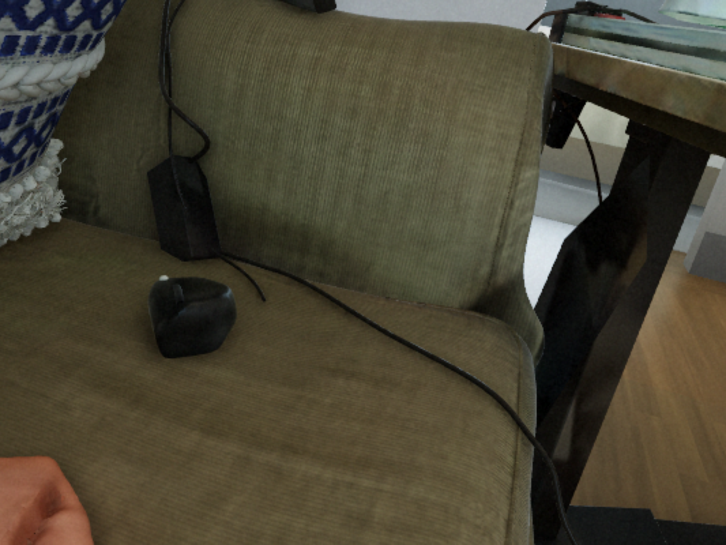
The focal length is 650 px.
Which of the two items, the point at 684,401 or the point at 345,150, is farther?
the point at 684,401

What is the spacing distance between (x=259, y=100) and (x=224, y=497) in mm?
424

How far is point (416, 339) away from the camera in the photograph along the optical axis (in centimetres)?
56.6

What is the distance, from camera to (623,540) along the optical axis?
913mm

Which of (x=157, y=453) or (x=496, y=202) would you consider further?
(x=496, y=202)

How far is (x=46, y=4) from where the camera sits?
458 millimetres

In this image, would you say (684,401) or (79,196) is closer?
(79,196)

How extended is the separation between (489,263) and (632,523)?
0.557 metres

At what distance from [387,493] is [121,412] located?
7.30 inches

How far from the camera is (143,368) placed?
0.481 metres

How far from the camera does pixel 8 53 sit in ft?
1.508

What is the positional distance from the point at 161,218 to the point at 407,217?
0.864ft

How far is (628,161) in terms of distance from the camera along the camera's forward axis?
73.7cm

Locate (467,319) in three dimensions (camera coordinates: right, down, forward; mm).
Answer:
(100, 45, 623)

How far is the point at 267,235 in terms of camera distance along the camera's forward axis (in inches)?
27.67

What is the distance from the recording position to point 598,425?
808mm

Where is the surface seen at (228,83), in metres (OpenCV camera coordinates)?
(-0.141, -0.197, 0.674)
